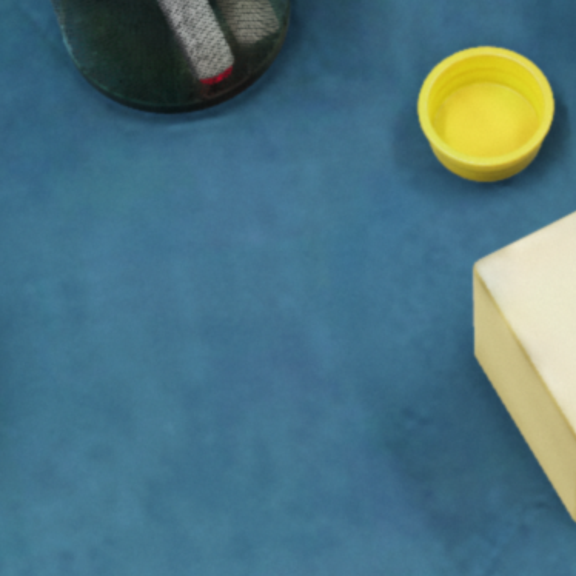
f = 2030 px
Q: For a two-finger grasp, how wide is the round yellow container at pixel (x=507, y=122)? Measure in centimeters. A rough figure will do. Just the number.
A: 5
Q: Measure the round yellow container at pixel (x=507, y=122) to the black pen cup at pixel (x=111, y=66), straight line. Measure in centimeters. A rough figure will do. Just the number.
A: 14
